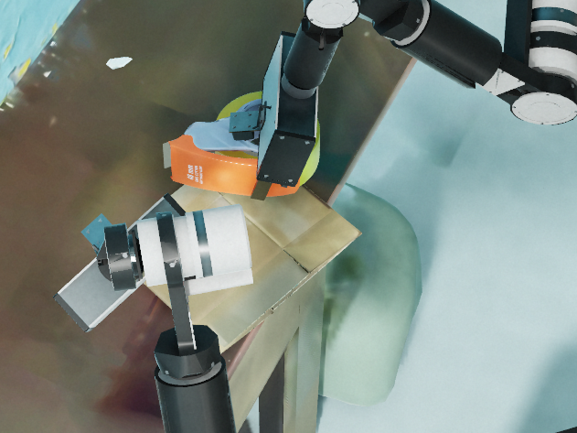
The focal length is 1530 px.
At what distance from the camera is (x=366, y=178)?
272.4 centimetres

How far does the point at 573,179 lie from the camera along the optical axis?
2.73 m

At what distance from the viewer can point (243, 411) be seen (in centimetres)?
187.4

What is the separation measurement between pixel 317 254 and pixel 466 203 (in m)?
0.99

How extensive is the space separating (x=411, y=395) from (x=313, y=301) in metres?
0.57

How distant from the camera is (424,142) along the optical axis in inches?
108.92

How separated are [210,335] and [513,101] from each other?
55.6 centimetres

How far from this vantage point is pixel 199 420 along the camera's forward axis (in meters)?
1.31

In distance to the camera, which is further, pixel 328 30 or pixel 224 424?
pixel 328 30

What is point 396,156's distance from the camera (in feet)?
9.02

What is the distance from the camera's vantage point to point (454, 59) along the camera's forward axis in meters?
1.60

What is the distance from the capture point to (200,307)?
1709 millimetres

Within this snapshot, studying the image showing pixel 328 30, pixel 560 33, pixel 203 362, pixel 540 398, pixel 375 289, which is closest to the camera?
pixel 203 362

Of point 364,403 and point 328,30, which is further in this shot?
point 364,403

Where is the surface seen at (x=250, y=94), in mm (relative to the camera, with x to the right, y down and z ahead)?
(-45, -141, 1776)

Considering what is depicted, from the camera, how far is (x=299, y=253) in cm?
174.8

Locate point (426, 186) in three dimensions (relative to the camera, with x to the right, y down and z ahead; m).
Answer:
(0.245, -0.054, 2.718)

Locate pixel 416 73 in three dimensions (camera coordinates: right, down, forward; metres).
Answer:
(0.238, -0.265, 2.847)

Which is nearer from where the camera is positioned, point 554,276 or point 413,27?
point 413,27

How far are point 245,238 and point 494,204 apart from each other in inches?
59.21

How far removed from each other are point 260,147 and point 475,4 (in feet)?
4.57

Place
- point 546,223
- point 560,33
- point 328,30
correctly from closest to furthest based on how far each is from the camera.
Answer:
point 328,30, point 560,33, point 546,223

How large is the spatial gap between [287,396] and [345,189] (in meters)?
0.33
